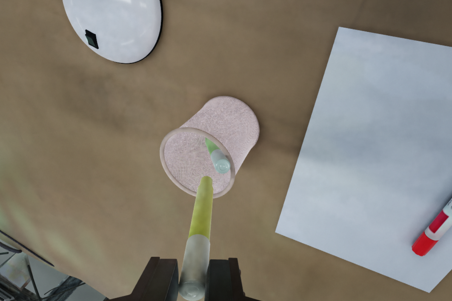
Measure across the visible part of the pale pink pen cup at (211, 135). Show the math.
True span ≈ 12.5 cm
Opposite edges: (182, 189), (233, 97)
Span in pixels = √((233 - 182)² + (189 - 97)²) = 105 px
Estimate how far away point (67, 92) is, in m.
0.480
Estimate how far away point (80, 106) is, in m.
0.484
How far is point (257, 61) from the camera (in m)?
0.329
